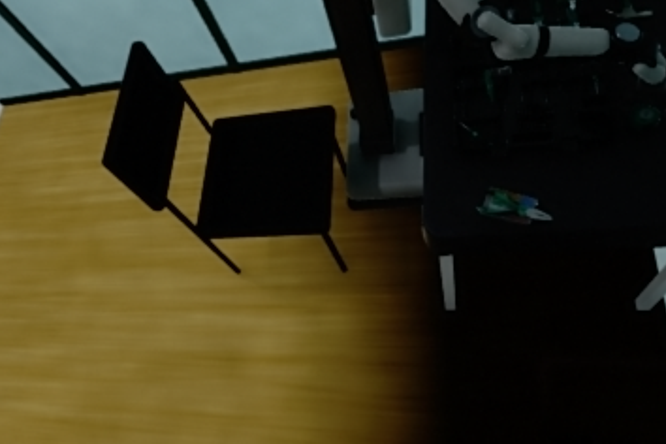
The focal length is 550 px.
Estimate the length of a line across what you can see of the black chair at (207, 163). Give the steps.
Real span ≈ 72.8 cm
Edge pixels: (109, 130), (330, 205)
Apparent span = √((330 − 109)² + (205 − 130)²) = 233 px
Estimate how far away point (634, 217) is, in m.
1.233
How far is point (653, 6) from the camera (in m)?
1.440
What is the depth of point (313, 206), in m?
1.802
